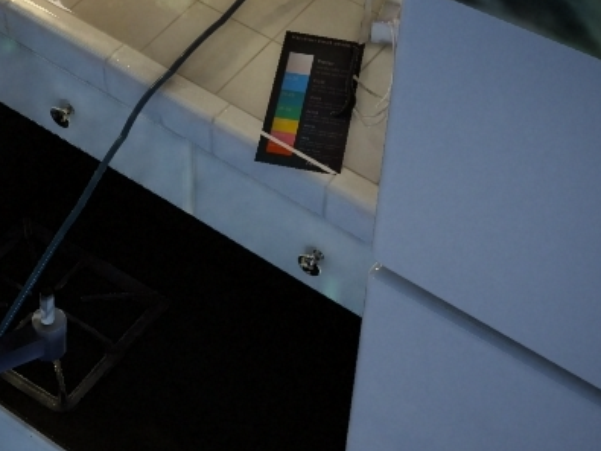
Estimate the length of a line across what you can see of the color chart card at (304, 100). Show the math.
Physical size ≈ 8.4 cm
Opposite edges: (270, 94), (341, 107)
Apparent size = √((341 − 270)² + (107 − 94)²) = 72 px
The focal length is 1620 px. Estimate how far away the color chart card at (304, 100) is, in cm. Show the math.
Distance = focal length × physical size ÷ apparent size = 1620 × 8.4 ÷ 72 = 189.0 cm
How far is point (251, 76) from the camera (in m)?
1.893
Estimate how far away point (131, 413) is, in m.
2.156
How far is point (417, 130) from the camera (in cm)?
126.6
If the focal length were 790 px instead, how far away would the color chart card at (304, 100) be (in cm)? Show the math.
Distance = focal length × physical size ÷ apparent size = 790 × 8.4 ÷ 72 = 92.2 cm
